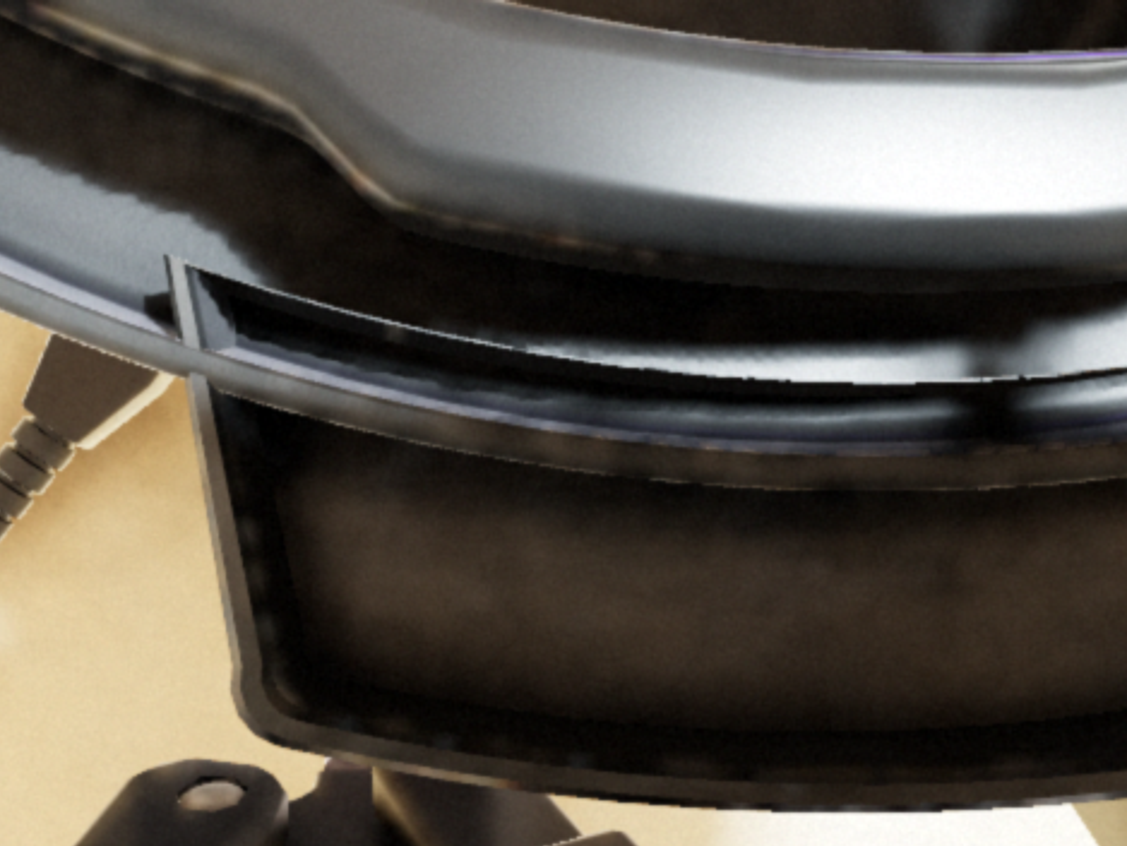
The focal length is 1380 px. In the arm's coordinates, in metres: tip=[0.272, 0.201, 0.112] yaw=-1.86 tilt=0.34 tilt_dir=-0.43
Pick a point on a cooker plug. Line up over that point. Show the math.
Cooker plug: pixel (109, 390)
Going straight down, the gripper lands at: (640, 579)
Error right in the image ≈ -0.111 m
Error up in the image ≈ 0.039 m
Image right, in the arm's axes = (cos(yaw), sin(yaw)) = (cos(-1.86), sin(-1.86)) = (-0.285, -0.958)
Image up, in the arm's axes = (-sin(yaw), cos(yaw)) = (0.958, -0.285)
Move = error right × image right + error up × image up = -0.111 × (-0.285, -0.958) + 0.039 × (0.958, -0.285) = (0.069, 0.095) m
New position = tip + move = (0.272, 0.201) + (0.069, 0.095) = (0.341, 0.296) m
Distance to move = √(0.069² + 0.095²) = 0.117 m
Lined up already (within 0.02 m)? 0.117 ≥ 0.02, so no
